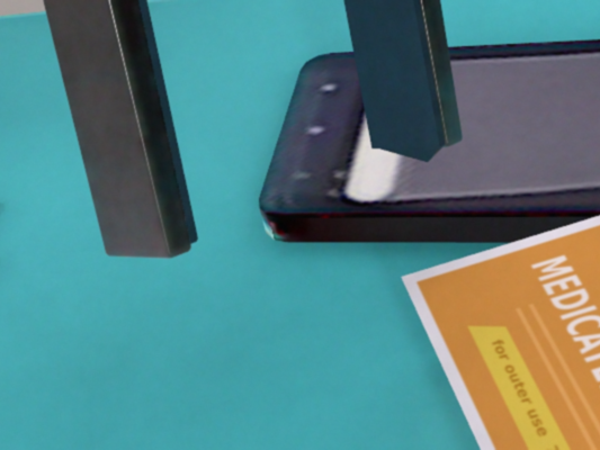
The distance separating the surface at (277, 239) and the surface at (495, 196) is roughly 59 millimeters.
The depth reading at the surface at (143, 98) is 300 millimeters.
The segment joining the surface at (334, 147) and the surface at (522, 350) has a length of 124 millimeters.
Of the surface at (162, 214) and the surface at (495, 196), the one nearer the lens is the surface at (162, 214).
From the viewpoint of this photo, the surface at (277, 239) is 430 millimeters away.
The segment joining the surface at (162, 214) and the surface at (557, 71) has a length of 181 millimeters.
